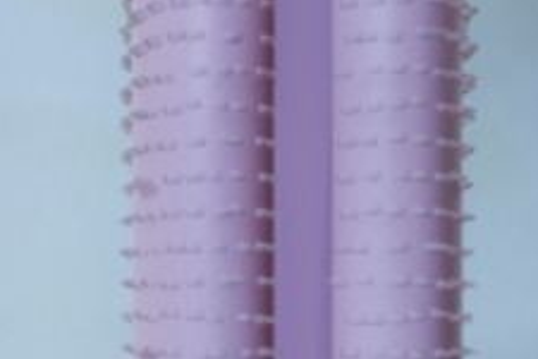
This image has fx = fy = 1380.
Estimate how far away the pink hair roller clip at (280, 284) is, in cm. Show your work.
Physical span ≈ 2.5 cm
Edges: (124, 284), (475, 284)
Span in pixels = 475 - 124 = 351 px
Depth = focal length * physical span / span in pixels = 1380 * 2.5 / 351 = 9.8 cm
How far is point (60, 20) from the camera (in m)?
0.171
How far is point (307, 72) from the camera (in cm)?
9.5
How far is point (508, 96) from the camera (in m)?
0.170
